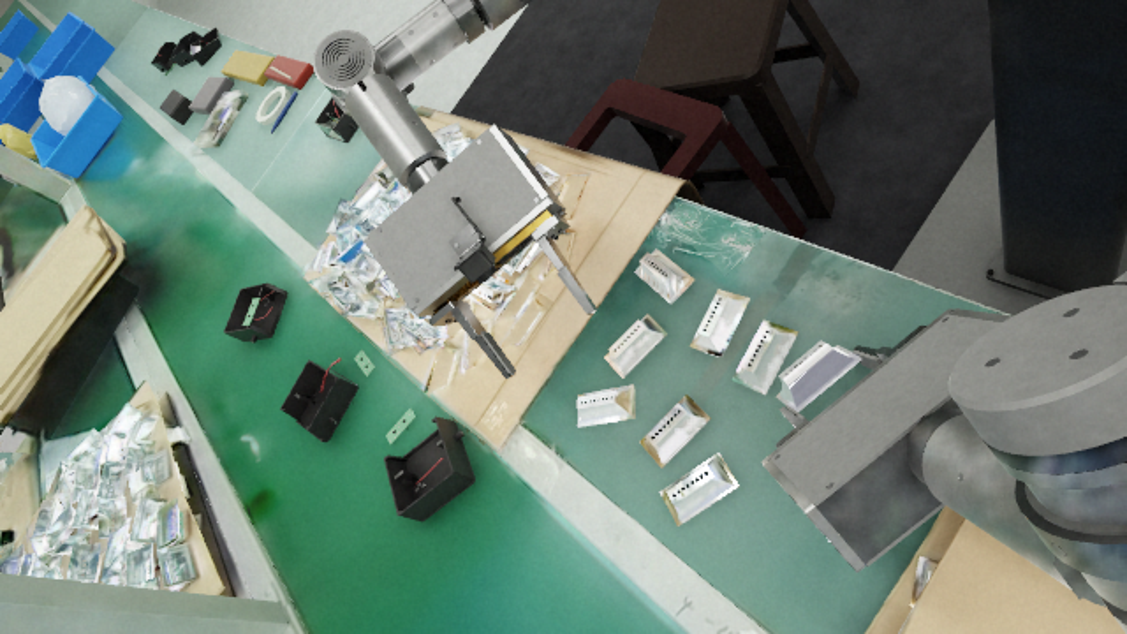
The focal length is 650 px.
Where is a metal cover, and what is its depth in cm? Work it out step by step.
Position in the image: (810, 375)
Edge pixels: (780, 400), (843, 348)
Size in the image = √((843 - 780)² + (400 - 348)²) = 82 px
Real size ≈ 6.2 cm
Distance = focal length × real size / size in the image = 650 × 6.2 / 82 = 49.1 cm
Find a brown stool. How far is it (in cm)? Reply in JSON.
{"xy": [717, 44], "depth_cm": 124.8}
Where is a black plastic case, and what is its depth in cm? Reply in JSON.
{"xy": [309, 404], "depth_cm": 90.5}
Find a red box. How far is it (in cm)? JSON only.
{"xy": [294, 66], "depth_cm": 141.1}
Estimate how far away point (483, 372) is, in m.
0.747
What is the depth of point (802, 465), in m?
0.373
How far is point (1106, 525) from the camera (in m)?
0.172
